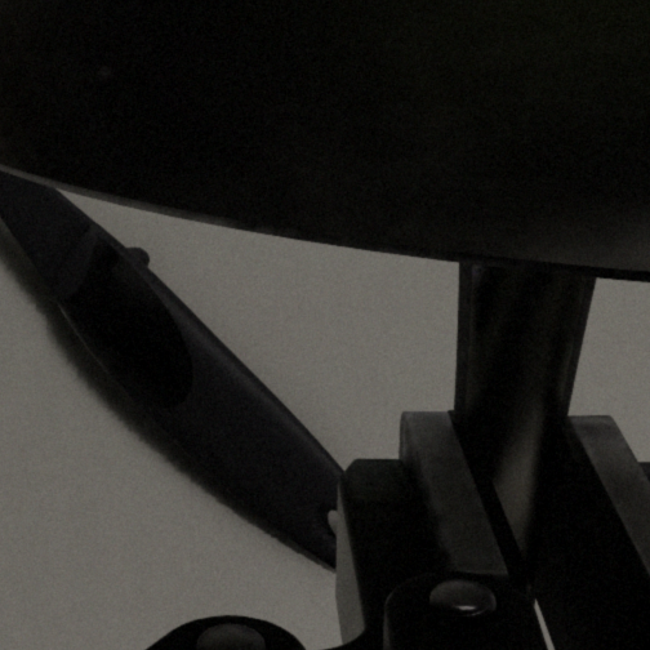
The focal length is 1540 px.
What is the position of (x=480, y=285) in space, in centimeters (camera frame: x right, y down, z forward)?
(1.5, -0.4, 15.1)

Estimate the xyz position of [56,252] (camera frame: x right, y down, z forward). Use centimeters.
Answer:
(-8.7, -2.3, 49.5)

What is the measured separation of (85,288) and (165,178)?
42.5cm

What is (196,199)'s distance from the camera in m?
0.059

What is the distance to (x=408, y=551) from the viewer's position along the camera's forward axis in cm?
14.4

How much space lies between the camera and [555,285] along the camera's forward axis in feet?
0.493

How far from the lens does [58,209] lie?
0.496 metres

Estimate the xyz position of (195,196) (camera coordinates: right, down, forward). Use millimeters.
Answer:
(-5, -5, 59)

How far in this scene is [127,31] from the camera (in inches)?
2.39

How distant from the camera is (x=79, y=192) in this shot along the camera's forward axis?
63 mm

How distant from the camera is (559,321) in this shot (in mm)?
153

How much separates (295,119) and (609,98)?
0.037 feet

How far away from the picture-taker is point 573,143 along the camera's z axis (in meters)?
0.052

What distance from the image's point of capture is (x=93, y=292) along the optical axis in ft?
1.565
